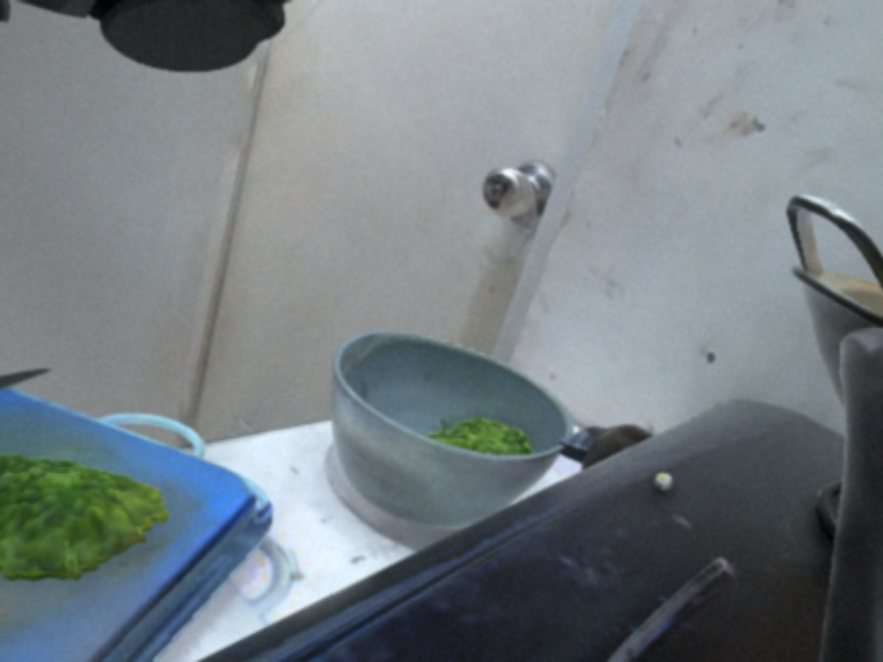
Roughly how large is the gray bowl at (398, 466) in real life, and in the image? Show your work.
Real size ≈ 13.6 cm
Opposite edges: (332, 399), (547, 471)
Size in pixels = √((547 − 332)² + (471 − 399)²) = 227 px
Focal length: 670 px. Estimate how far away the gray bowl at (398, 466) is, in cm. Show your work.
Distance from the camera = focal length × real size ÷ size in pixels = 670 × 13.6 ÷ 227 = 40.1 cm
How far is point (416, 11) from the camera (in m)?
0.82
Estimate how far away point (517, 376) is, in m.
0.51
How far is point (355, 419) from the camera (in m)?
0.39
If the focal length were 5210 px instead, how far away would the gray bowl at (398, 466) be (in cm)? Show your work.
Distance from the camera = focal length × real size ÷ size in pixels = 5210 × 13.6 ÷ 227 = 312.1 cm
